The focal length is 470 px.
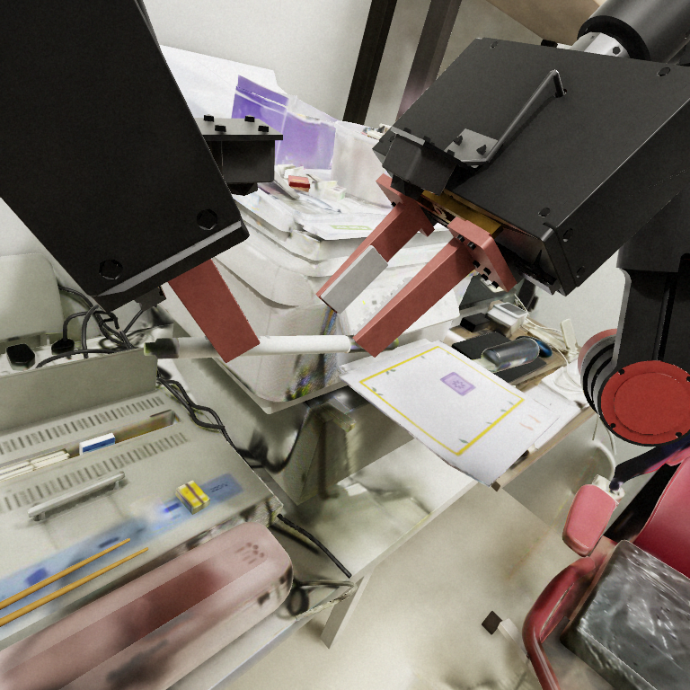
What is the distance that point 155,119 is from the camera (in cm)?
10.2

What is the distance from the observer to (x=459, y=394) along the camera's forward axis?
569mm

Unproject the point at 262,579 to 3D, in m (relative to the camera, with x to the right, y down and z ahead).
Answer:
(-0.082, 0.234, 0.467)

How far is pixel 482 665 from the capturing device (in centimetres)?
120.7

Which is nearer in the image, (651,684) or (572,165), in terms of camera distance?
(572,165)

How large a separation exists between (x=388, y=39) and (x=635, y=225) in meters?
0.904

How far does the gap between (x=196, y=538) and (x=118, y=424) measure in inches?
7.71

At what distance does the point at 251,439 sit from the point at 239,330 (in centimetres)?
49.2

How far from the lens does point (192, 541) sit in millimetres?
492

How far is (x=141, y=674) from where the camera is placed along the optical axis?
1.242 feet

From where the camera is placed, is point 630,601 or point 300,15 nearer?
point 300,15

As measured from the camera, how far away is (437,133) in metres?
0.250

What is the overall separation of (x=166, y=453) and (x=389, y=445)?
0.339 meters

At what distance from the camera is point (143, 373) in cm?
63.5

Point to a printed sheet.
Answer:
[440,406]

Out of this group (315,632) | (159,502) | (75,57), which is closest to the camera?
(75,57)

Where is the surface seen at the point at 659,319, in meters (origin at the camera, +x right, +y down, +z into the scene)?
(0.205, -0.017, 0.304)

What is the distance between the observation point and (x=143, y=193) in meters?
0.109
